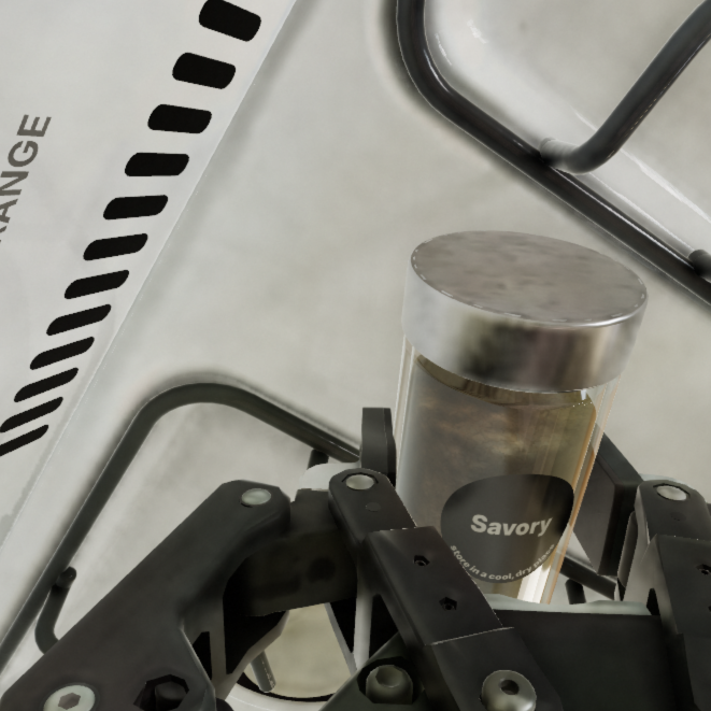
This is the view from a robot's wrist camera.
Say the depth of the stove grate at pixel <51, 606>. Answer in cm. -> 24.8
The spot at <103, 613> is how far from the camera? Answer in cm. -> 8.7
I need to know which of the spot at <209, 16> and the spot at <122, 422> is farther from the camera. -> spot at <122, 422>
